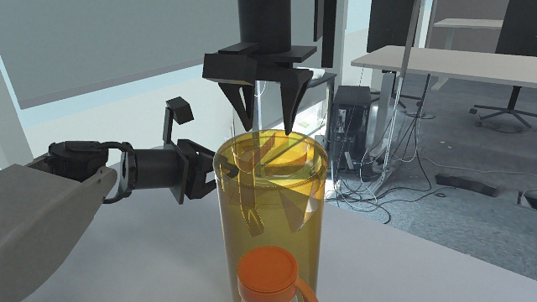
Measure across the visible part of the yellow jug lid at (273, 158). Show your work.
Actual span: about 13.8 cm
Edge pixels: (219, 176), (320, 144)
Span in the image = sqrt((320 - 219)^2 + (176 - 144)^2) = 106 px
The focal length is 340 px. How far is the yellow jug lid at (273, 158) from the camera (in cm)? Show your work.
Depth = focal length * actual span / span in the image = 340 * 13.8 / 106 = 44.3 cm
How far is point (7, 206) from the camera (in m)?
0.32
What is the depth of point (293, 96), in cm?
36.4
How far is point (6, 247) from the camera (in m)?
0.30
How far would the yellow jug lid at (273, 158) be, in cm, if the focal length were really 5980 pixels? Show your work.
Depth = focal length * actual span / span in the image = 5980 * 13.8 / 106 = 778.5 cm
